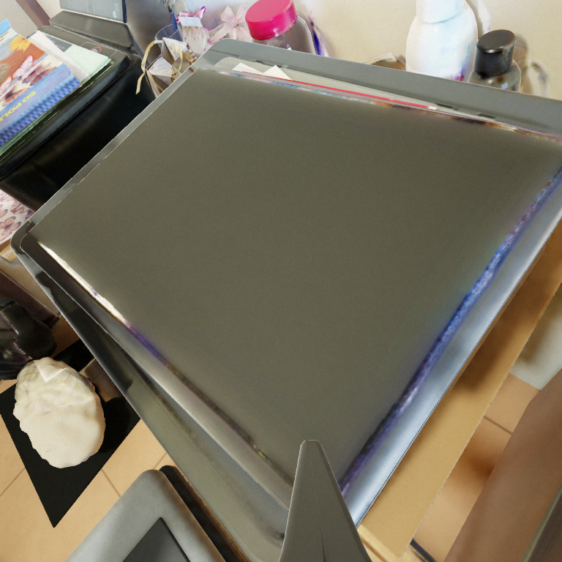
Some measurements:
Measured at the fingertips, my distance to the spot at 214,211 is 21.2 centimetres.
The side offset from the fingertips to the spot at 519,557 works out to 19.8 centimetres to the right.
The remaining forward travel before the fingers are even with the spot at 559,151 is 16.1 centimetres.
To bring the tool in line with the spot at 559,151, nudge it right.
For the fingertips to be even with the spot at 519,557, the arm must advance 7.7 centimetres.
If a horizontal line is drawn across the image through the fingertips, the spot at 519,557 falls below it.
